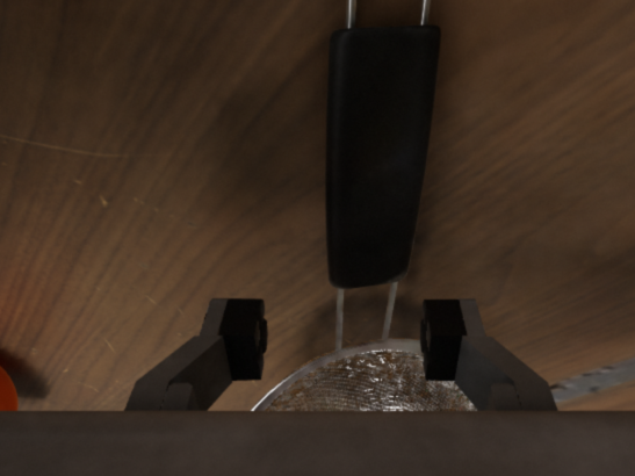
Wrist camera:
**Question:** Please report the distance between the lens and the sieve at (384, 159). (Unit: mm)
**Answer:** about 165 mm

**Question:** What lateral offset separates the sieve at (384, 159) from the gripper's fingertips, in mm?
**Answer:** right by 12 mm

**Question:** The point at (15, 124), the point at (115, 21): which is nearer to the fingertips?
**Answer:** the point at (115, 21)

